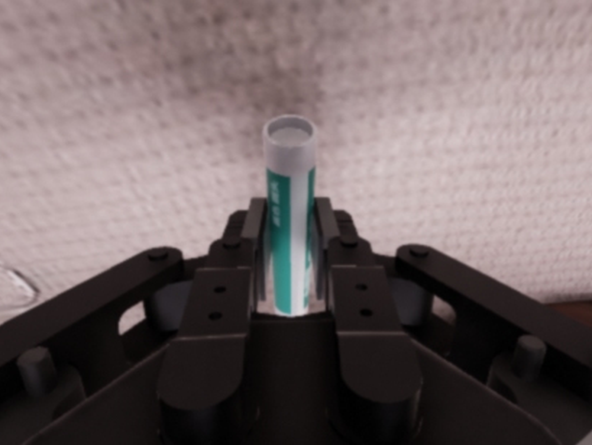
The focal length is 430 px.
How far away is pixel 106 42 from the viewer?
0.488ft

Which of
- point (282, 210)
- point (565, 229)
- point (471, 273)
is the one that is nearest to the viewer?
point (471, 273)

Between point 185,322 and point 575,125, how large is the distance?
0.587 ft

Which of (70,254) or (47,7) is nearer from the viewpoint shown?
(47,7)

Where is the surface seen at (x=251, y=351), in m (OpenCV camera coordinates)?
(-0.008, 0.024, 0.079)

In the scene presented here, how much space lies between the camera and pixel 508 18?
143mm

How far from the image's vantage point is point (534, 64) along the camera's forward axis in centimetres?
15.5

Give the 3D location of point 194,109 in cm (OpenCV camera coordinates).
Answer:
(-3.9, -4.3, 16.8)

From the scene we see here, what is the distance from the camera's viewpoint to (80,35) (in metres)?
0.15

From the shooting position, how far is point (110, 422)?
65mm

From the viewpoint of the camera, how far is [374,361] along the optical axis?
64 mm

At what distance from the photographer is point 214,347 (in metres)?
0.07

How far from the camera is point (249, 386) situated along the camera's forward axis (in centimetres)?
7.1

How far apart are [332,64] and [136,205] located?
113mm

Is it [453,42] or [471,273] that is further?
[453,42]

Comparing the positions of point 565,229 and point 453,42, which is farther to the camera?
point 565,229

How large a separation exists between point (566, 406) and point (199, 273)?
2.99 inches

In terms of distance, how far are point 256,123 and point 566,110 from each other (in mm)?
126

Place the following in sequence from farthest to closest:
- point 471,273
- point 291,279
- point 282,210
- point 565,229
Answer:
point 565,229, point 291,279, point 282,210, point 471,273

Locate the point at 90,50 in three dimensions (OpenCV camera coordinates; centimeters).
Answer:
(-7.0, -5.9, 15.1)

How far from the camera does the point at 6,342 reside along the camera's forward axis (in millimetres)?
81

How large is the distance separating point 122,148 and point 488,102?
15.0 cm
